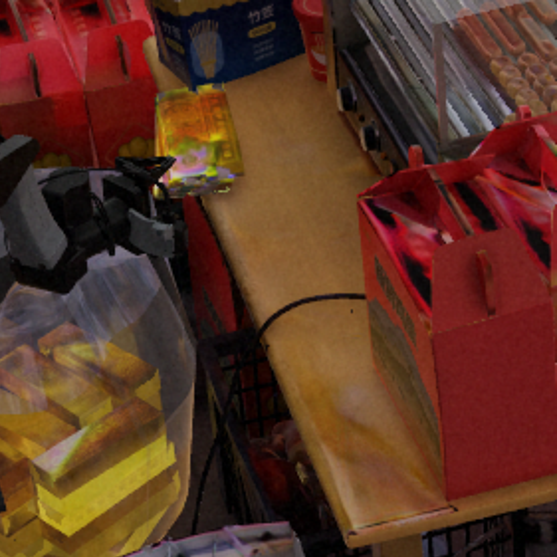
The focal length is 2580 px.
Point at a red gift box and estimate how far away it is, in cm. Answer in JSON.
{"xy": [437, 296], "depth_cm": 279.3}
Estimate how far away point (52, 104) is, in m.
4.058
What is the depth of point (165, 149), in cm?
359.1
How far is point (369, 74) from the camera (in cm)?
349.1
